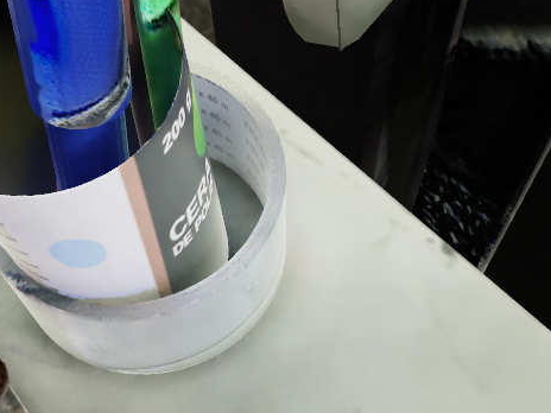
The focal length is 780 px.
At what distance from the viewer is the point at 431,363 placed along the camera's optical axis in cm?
23.7

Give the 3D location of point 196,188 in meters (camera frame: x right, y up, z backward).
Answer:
(-0.019, 0.004, -0.190)

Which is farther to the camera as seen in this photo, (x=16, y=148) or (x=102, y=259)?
(x=16, y=148)

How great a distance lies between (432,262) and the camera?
25.4 cm

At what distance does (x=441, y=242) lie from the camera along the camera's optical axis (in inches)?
10.15

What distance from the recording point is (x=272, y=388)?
0.233 meters

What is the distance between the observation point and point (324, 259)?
0.255 meters

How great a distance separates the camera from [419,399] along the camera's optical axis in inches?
9.12

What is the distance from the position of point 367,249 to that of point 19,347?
0.379ft

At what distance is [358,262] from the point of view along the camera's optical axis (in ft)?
0.834

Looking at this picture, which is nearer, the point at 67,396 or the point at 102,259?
the point at 102,259

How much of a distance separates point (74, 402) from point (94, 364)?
0.013 metres

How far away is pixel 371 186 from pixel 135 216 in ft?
0.384

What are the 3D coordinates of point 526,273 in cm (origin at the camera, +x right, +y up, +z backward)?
(14.0, -3.8, -44.0)

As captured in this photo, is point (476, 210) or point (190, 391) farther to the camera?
point (476, 210)

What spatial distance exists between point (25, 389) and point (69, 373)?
0.014 metres

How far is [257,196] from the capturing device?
26.7cm

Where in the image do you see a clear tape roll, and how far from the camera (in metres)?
(232,131), 0.250 metres
